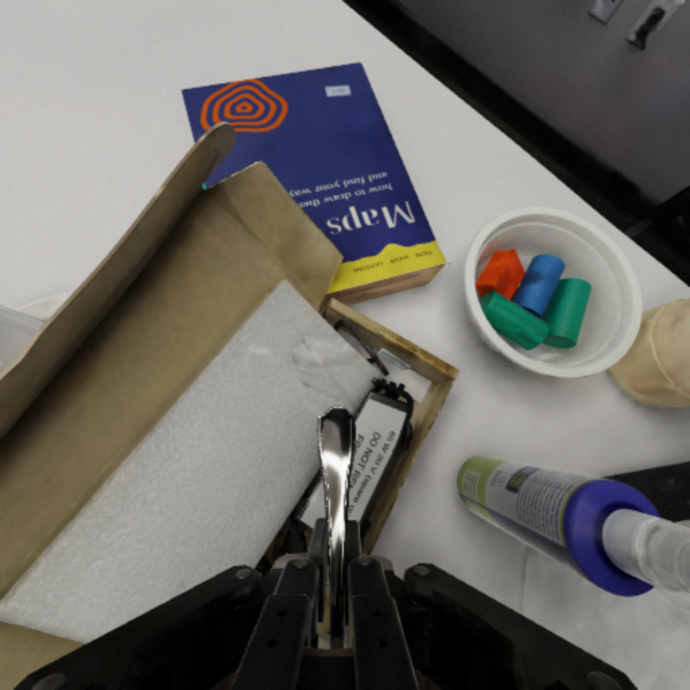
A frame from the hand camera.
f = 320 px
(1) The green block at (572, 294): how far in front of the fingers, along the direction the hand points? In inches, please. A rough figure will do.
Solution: 5 in
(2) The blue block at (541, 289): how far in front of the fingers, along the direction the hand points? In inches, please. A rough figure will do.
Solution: 5 in
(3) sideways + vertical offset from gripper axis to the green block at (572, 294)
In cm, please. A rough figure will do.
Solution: right 21 cm, up 15 cm
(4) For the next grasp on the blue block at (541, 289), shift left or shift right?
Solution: right
